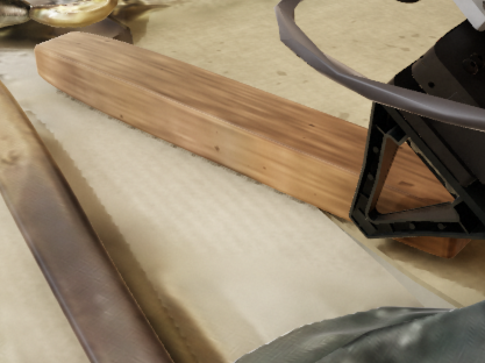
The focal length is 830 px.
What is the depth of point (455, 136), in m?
0.286
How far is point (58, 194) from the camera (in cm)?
34.3
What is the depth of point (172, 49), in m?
0.548
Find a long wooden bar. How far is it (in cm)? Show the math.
Location: (38, 178)
Endpoints: (39, 269), (97, 234)
Size in the image = sqrt((97 - 39)^2 + (269 - 234)^2) = 68 px
Physical size ≈ 2.7 cm
Depth = focal length * physical size / size in the image = 830 * 2.7 / 68 = 33.0 cm
